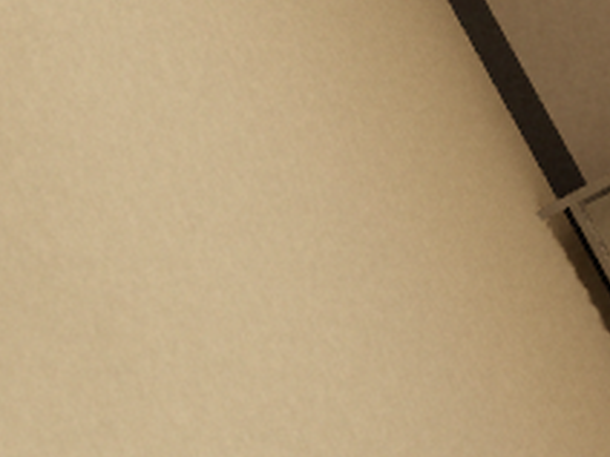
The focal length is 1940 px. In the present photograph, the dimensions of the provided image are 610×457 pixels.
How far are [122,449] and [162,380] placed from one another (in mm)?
223

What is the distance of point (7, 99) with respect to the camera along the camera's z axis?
98.18 inches

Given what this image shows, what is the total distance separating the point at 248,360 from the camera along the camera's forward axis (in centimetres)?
283.1

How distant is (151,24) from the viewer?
3.20 meters

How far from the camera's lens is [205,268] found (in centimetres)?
285.7

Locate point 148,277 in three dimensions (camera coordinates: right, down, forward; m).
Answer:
(-0.213, 0.067, 2.635)

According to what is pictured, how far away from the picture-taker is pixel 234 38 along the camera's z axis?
3.61 m

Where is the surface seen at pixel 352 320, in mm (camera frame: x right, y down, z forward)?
(82, 159, 3398)

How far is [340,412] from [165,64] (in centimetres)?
62.8

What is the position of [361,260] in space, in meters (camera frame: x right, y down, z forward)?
(0.104, 0.058, 3.640)

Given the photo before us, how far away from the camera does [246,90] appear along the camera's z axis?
3509mm

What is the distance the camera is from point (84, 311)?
2390 mm

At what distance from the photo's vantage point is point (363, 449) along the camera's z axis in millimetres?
3106

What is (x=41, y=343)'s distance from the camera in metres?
2.24
